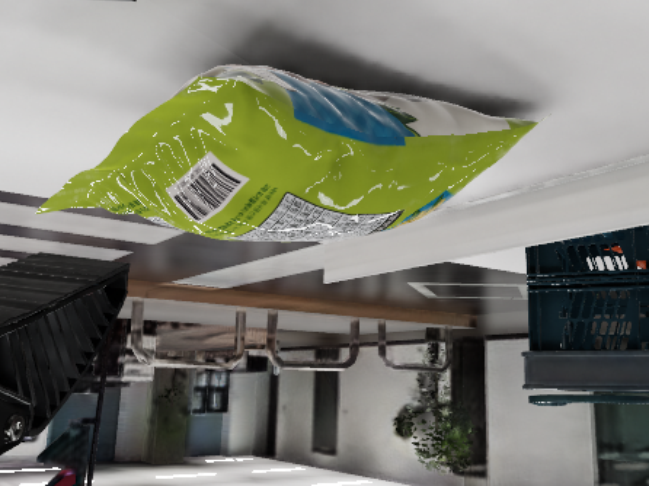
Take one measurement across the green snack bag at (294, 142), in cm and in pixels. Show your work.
True size ≈ 7.4 cm
Opposite edges: (281, 241), (304, 78)
Size in the image = sqrt((304 - 281)^2 + (241 - 78)^2) = 165 px
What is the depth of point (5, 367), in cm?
13.8
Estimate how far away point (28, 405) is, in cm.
14.6
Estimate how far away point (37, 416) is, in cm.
15.5
